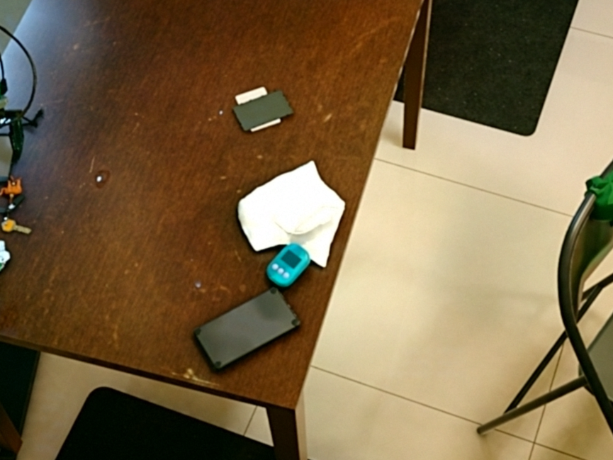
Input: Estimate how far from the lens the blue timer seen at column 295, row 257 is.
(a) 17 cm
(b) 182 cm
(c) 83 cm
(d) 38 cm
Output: b
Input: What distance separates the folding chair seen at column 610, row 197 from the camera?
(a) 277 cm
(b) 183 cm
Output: b
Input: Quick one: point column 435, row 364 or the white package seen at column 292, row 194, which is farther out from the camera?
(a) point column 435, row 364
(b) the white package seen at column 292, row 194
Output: a
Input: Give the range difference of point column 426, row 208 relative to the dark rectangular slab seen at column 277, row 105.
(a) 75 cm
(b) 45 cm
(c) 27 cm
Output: a
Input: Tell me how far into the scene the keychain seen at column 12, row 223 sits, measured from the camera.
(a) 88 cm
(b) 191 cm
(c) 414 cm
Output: b
